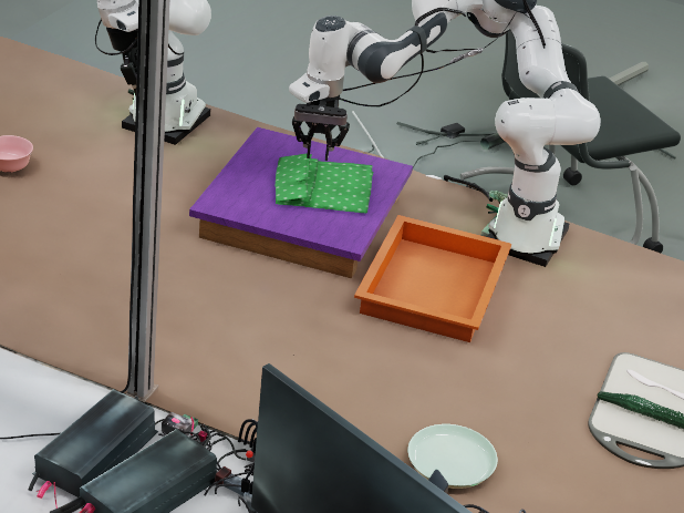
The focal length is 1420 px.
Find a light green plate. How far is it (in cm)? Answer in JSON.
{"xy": [456, 461], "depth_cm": 289.1}
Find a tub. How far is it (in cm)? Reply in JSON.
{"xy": [444, 281], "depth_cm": 341.9}
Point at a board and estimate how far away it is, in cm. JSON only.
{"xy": [235, 205], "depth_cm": 343.7}
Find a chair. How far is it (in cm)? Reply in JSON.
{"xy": [630, 121], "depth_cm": 478.8}
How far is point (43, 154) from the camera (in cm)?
369.9
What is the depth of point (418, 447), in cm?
291.3
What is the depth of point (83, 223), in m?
3.456
